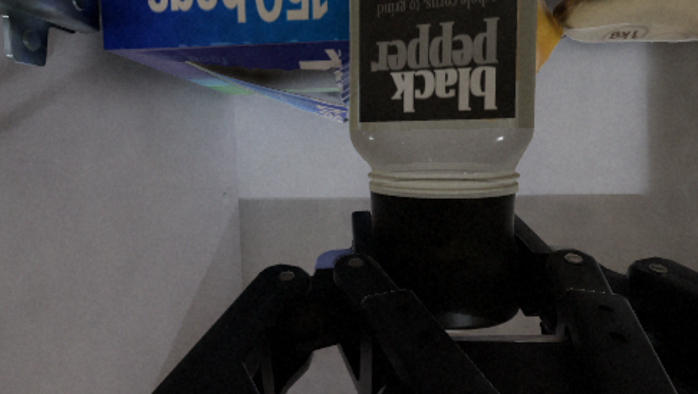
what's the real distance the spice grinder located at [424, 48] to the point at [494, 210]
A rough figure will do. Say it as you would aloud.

Two inches.

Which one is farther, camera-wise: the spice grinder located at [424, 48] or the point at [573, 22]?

The point at [573, 22].

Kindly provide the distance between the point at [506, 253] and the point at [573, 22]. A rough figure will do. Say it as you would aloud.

Ten inches.

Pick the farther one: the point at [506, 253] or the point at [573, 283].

The point at [506, 253].

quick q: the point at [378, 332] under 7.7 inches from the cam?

Yes.

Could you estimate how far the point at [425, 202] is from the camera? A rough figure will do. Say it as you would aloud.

Five inches.

